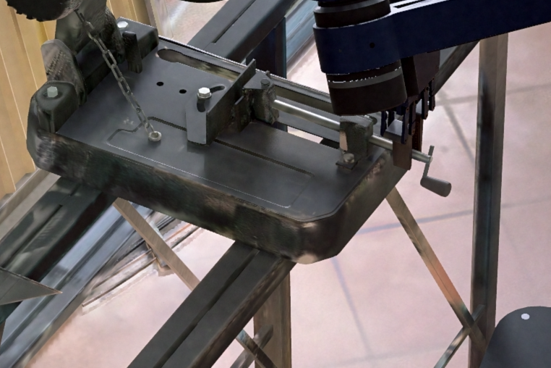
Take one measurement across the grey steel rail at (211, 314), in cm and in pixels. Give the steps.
True size ~ 7.4 cm
Edges: (188, 295), (236, 336)
Apparent size = sqrt((236 - 188)**2 + (336 - 295)**2) = 63 px
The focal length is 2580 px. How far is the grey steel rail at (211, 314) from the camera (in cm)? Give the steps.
Depth = focal length * true size / apparent size = 2580 * 7.4 / 63 = 303.0 cm
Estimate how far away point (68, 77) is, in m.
3.165
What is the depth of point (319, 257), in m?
3.015
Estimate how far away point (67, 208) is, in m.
3.117
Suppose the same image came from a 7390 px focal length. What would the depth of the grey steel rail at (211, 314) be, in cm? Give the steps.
Depth = focal length * true size / apparent size = 7390 * 7.4 / 63 = 868.0 cm
